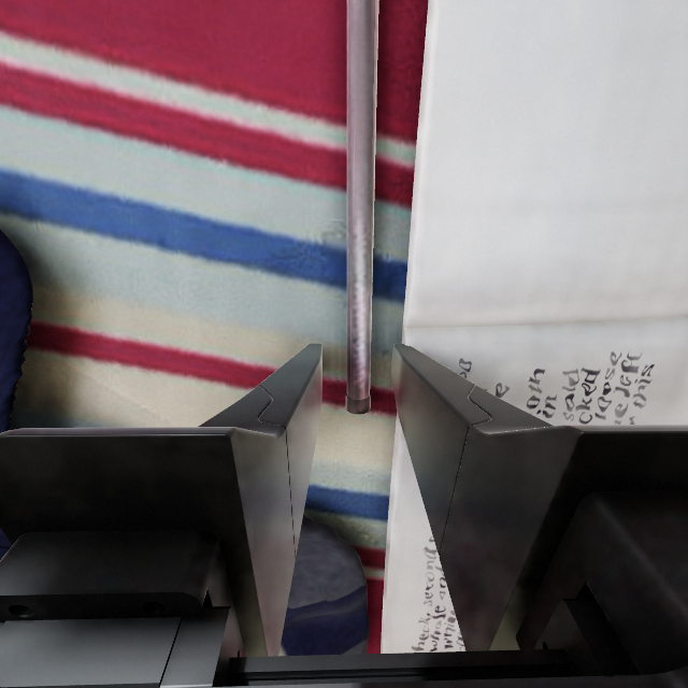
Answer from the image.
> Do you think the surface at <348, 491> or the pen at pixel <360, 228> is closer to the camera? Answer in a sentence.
Of the surface at <348, 491> and the pen at pixel <360, 228>, the shallower in depth is the pen at pixel <360, 228>.
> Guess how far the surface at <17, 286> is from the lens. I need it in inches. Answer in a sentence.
The z-distance from the camera to the surface at <17, 286> is 3.6 inches.
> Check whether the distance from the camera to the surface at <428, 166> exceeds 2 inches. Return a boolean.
True
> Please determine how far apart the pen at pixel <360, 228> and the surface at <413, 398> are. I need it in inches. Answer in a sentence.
The distance from the pen at pixel <360, 228> to the surface at <413, 398> is 1.8 inches.
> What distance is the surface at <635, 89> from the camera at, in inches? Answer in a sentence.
In this image, the depth of the surface at <635, 89> is roughly 3.4 inches.
